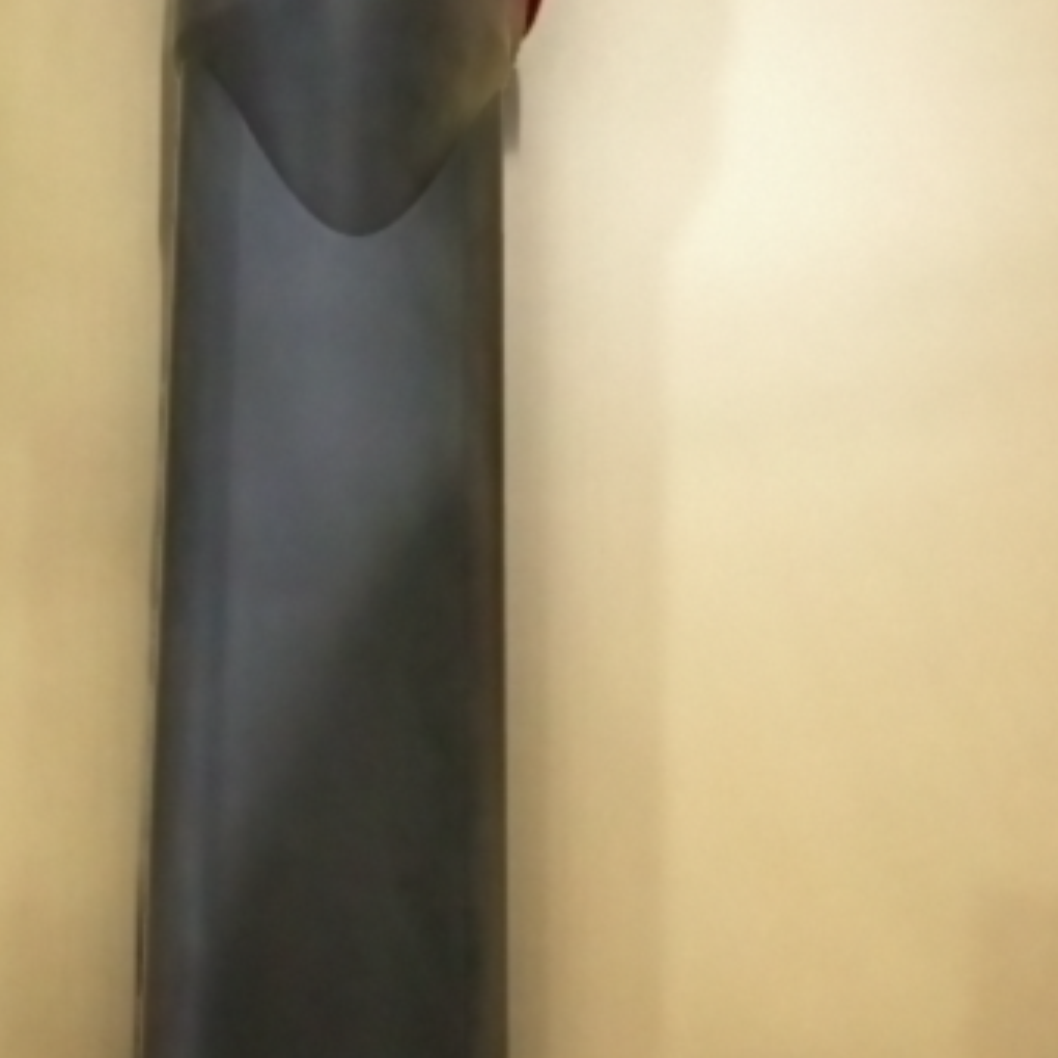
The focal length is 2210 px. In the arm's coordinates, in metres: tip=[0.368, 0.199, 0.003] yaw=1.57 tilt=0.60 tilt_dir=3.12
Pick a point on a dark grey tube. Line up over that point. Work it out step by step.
Dark grey tube: at (312, 508)
Spot straight below the gripper: (350, 1026)
Gap right in the picture ≈ -0.004 m
Gap up in the picture ≈ 0.046 m
Picture right, in the arm's axes = (cos(yaw), sin(yaw)) = (cos(1.57), sin(1.57)) = (0.001, 1.000)
Picture up, in the arm's axes = (-sin(yaw), cos(yaw)) = (-1.000, 0.001)
Move = gap right × picture right + gap up × picture up = -0.004 × (0.001, 1.000) + 0.046 × (-1.000, 0.001) = (-0.046, -0.004) m
New position = tip + move = (0.368, 0.199) + (-0.046, -0.004) = (0.322, 0.195) m
Length of the move = √((-0.046)² + (-0.004)²) = 0.046 m
Lined up before moving (within 0.02 m)? 0.046 ≥ 0.02, so no
